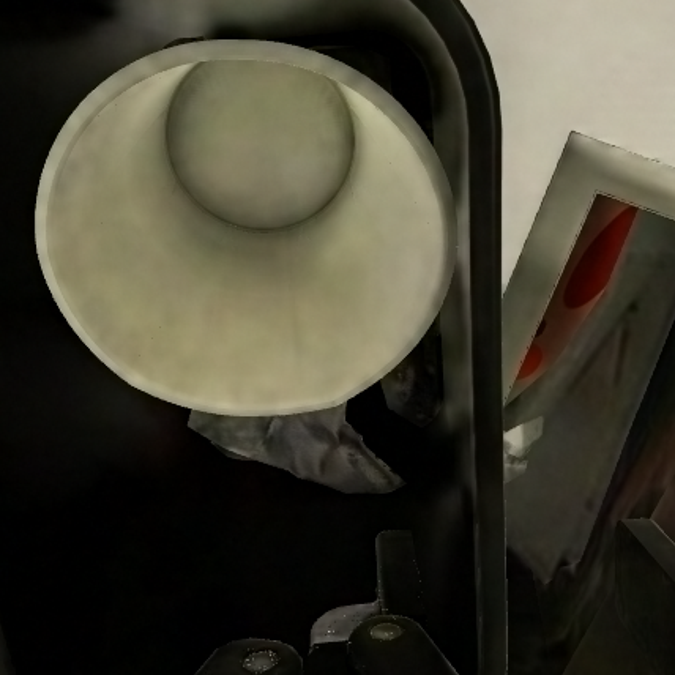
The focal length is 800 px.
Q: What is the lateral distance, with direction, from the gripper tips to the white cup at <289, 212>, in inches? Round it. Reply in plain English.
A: Roughly 2 in left.
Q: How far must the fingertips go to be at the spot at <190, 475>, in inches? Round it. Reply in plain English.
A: Something like 7 in.
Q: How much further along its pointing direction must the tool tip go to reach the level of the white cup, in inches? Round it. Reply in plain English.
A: About 5 in.
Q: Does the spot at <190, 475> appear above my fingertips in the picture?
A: Yes.
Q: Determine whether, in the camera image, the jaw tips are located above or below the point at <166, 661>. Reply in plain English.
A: The jaw tips appear above the point at <166, 661> in the camera image.
